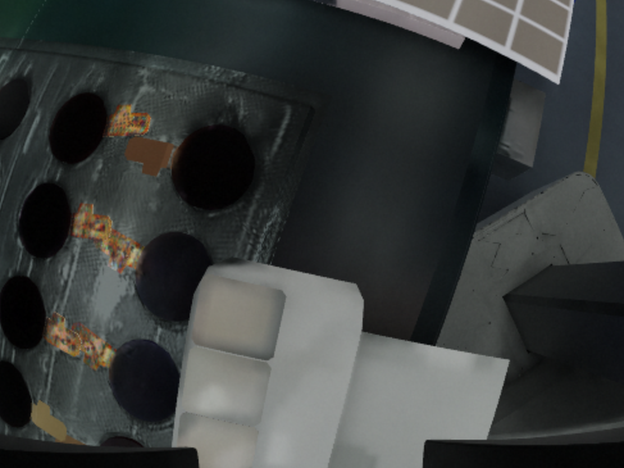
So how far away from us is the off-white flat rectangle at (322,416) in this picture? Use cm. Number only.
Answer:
14.3
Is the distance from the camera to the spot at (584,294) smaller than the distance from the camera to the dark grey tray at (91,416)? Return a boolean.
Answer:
false
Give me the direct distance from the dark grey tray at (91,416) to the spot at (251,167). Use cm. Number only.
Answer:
15.3
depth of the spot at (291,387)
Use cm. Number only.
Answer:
14.3
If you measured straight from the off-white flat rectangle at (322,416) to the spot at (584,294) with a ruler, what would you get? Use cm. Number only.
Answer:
43.2
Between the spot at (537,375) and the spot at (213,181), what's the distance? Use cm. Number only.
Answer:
64.7
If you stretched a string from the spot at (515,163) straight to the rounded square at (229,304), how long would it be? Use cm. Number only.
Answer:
16.2
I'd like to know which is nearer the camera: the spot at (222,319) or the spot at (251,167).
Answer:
spot at (222,319)
